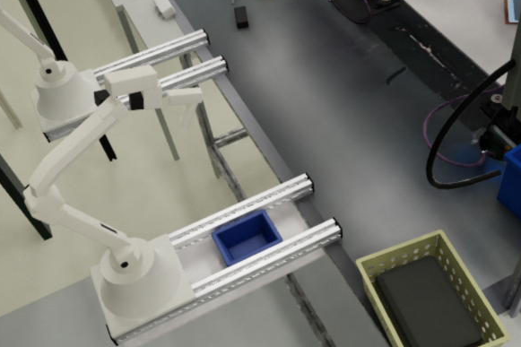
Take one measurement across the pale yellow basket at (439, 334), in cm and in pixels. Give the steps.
Physical span ≈ 15.8 cm
Edges: (383, 328), (476, 282)
Apparent span = √((476 − 383)² + (328 − 282)²) = 104 px
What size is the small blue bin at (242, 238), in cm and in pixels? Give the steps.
Physical span ≈ 11.1 cm
Edges: (218, 250), (274, 224)
Apparent span = √((274 − 218)² + (250 − 224)²) = 62 px
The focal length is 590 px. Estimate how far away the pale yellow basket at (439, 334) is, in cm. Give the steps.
Distance from the camera = focal length × physical span ÷ apparent span = 590 × 15.8 ÷ 104 = 89.6 cm
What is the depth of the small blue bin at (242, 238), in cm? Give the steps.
Distance from the camera = focal length × physical span ÷ apparent span = 590 × 11.1 ÷ 62 = 105.6 cm
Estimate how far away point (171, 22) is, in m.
1.53
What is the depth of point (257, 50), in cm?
142.6
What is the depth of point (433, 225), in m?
1.08
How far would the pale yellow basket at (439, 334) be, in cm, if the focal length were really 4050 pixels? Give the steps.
Distance from the camera = focal length × physical span ÷ apparent span = 4050 × 15.8 ÷ 104 = 615.3 cm
